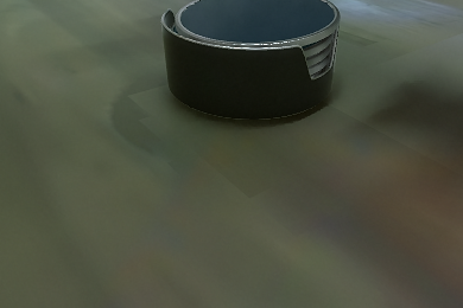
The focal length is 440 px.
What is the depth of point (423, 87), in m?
0.313
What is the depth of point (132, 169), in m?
0.217
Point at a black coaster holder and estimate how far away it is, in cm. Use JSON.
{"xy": [247, 70], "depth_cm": 24.3}
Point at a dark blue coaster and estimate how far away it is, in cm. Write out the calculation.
Location: (213, 13)
Endpoints: (174, 18), (340, 18)
Size in the image = 340 - 174 = 166 px
Real size ≈ 10.4 cm
Distance from the camera = focal length * real size / size in the image = 440 * 10.4 / 166 = 27.6 cm
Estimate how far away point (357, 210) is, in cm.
20.0
